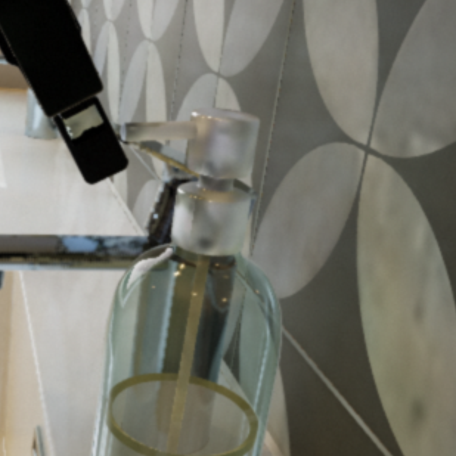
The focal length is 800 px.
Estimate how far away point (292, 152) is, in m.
0.433
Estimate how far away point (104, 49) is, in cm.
101.2
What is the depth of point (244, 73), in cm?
51.2
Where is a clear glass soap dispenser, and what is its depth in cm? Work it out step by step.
Pixel: (183, 301)
Edges: (112, 301), (281, 317)
Size in pixels = √((281 − 112)² + (317 − 301)²) = 170 px
Physical size ≈ 6.9 cm
Distance from the camera = focal length × physical size ÷ size in pixels = 800 × 6.9 ÷ 170 = 32.5 cm
